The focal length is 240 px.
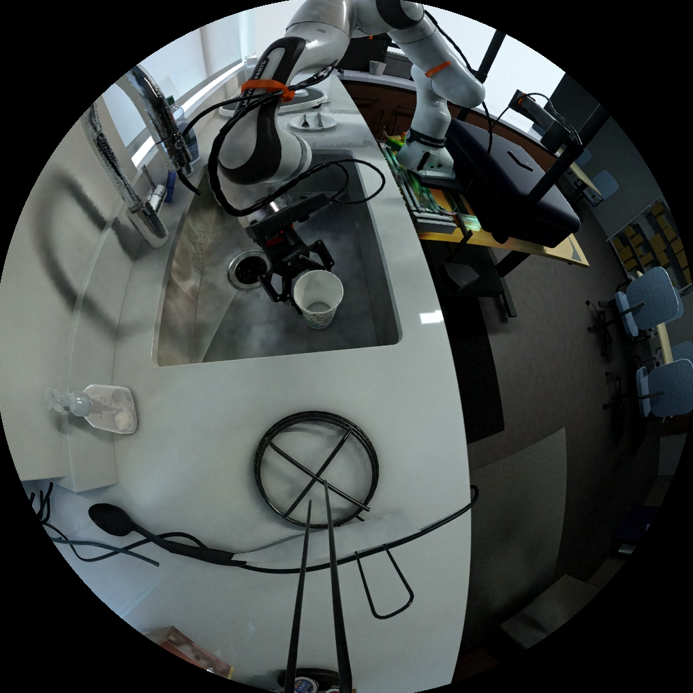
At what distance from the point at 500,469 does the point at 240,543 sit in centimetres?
150.3

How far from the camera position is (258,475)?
261 mm

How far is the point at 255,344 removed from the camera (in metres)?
0.504

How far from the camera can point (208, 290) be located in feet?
1.723

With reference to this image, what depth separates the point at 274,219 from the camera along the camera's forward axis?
0.305 metres

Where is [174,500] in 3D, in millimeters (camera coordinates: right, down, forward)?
(-262, 234, 250)

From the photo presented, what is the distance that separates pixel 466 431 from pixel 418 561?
109.6 cm

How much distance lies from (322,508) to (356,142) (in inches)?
33.44

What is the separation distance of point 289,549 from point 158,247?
1.853 feet

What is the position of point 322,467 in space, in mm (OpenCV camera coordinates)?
(-29, 146, 266)

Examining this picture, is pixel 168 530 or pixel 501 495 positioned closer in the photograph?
pixel 168 530

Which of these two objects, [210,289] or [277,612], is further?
[210,289]

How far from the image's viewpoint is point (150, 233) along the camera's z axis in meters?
0.319

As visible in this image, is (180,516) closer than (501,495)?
Yes

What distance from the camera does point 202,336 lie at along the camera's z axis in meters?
0.492

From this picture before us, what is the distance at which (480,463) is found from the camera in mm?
1158

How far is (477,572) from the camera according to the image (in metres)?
0.929
